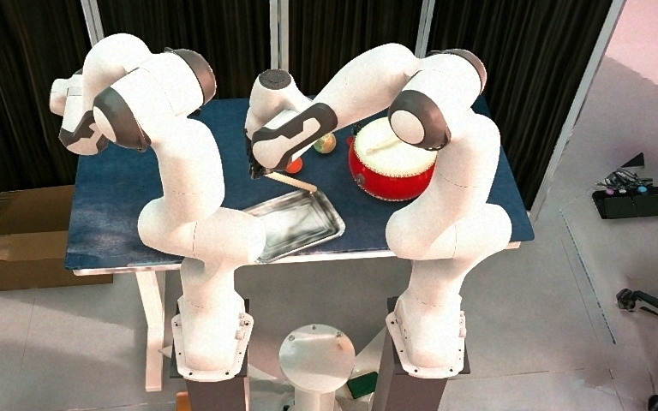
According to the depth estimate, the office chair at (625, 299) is 272 cm from the camera.
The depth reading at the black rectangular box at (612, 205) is 304 cm.
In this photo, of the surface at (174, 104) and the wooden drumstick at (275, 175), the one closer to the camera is the surface at (174, 104).
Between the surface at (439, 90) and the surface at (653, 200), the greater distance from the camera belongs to the surface at (653, 200).
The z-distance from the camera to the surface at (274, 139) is 156 cm.
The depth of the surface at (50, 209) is 270 cm.
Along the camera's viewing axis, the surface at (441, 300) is 168 cm out.
